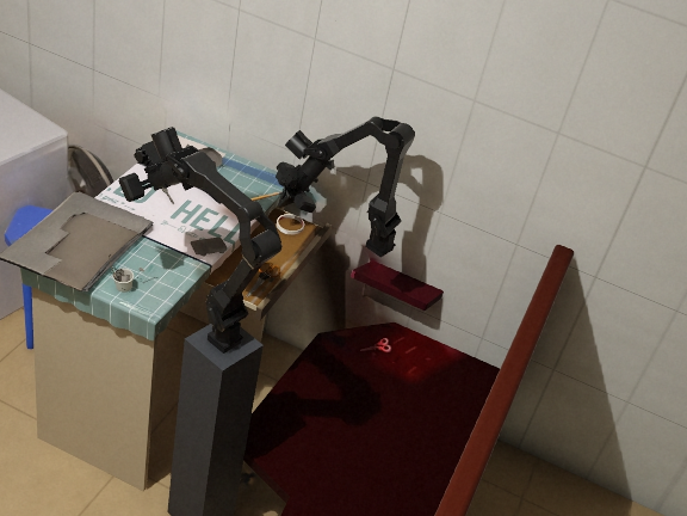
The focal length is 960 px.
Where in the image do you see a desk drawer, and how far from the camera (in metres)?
[268, 294], 2.727 metres

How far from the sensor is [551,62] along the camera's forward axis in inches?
99.52

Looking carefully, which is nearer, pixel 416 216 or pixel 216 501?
pixel 216 501

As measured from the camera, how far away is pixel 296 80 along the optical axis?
2.897 m

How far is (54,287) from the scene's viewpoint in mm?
2547

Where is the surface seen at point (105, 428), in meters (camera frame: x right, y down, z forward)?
(-0.695, 0.497, 2.845)

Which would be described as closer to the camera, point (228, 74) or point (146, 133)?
point (228, 74)

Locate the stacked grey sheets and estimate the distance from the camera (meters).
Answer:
(72, 232), 2.636 meters

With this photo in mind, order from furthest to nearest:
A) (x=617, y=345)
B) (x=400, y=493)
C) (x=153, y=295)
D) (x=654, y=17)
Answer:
(x=617, y=345) → (x=400, y=493) → (x=153, y=295) → (x=654, y=17)

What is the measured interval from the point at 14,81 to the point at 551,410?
7.061 feet

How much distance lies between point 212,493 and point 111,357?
48.0 centimetres

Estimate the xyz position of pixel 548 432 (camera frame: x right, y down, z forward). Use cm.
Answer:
(69.1, 59.1, 323.5)

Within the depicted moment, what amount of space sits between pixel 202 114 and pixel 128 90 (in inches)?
10.93

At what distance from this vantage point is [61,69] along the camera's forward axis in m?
3.266

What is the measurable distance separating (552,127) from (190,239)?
3.464 feet

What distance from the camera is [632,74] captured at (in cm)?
245.3

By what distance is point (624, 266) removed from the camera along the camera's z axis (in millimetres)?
2767

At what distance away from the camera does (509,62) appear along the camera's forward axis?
8.456 ft

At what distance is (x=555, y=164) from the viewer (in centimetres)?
268.3
